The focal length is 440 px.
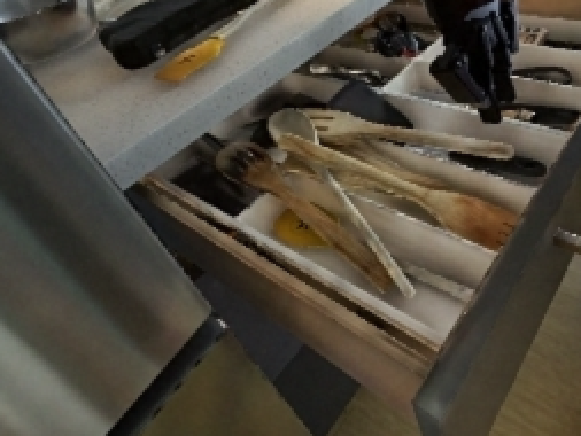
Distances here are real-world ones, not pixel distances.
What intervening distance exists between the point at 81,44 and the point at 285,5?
13.79 inches

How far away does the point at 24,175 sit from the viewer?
22.0 cm

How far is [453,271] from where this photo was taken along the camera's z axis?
1.378 ft

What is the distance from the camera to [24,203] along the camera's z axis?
22.4 centimetres

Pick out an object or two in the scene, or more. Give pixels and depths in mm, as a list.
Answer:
- open drawer (448, 418): 255 mm
- steel pan (24, 30): 694 mm
- wooden turner (494, 230): 424 mm
- black oven mitts (141, 37): 588 mm

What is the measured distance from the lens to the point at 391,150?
52.0 cm

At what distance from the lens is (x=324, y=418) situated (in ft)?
3.33

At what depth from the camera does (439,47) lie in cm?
66.0

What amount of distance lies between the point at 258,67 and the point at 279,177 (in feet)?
0.45

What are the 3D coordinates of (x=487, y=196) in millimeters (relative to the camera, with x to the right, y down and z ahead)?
(224, -25, 446)

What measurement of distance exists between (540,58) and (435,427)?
55.1 centimetres

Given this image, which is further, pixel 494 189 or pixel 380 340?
pixel 494 189

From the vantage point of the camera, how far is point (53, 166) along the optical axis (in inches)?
8.93

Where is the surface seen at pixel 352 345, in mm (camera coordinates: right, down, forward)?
(57, 95, 353)

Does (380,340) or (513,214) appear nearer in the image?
(380,340)

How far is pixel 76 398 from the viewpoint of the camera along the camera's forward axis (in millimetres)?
277

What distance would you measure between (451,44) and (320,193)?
235mm
